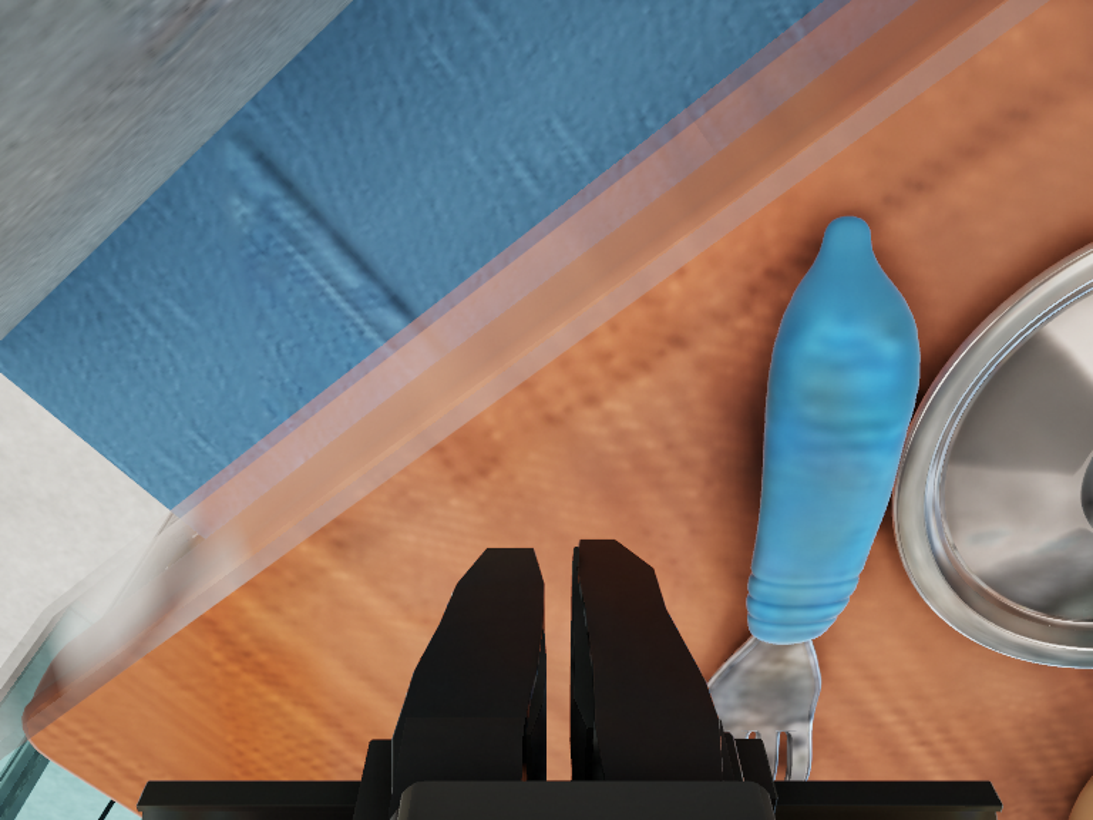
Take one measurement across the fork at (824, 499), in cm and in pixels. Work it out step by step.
True size ≈ 2.2 cm
Edge pixels: (761, 487), (885, 512)
Size in the image = sqrt((885 - 761)^2 + (512 - 487)^2) = 126 px
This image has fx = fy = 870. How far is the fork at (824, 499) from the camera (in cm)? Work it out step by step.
Depth = focal length * true size / size in the image = 870 * 2.2 / 126 = 15.2 cm
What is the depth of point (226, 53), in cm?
23.1
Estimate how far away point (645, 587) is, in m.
0.121
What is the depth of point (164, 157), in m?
0.292
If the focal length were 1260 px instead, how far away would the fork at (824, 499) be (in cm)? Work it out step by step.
Depth = focal length * true size / size in the image = 1260 * 2.2 / 126 = 22.0 cm
